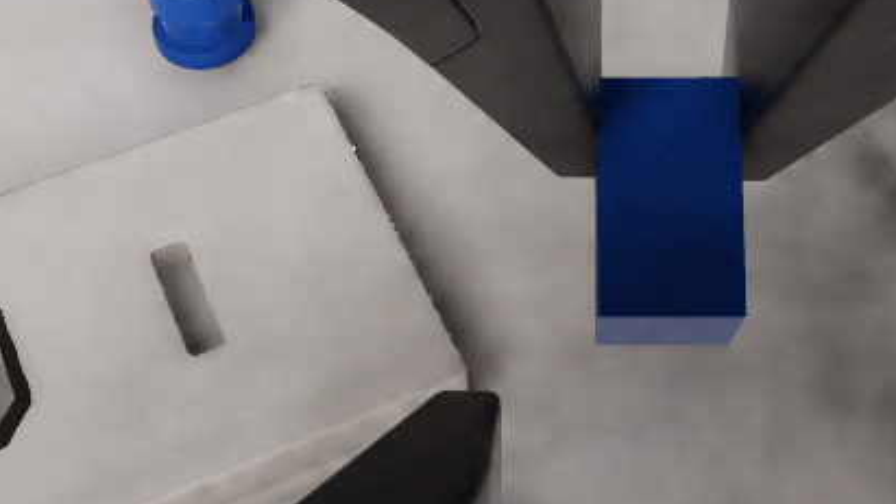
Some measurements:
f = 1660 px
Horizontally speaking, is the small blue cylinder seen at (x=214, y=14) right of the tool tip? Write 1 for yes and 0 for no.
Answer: 0
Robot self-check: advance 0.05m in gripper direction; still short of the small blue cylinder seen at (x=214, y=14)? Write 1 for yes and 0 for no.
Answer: 1
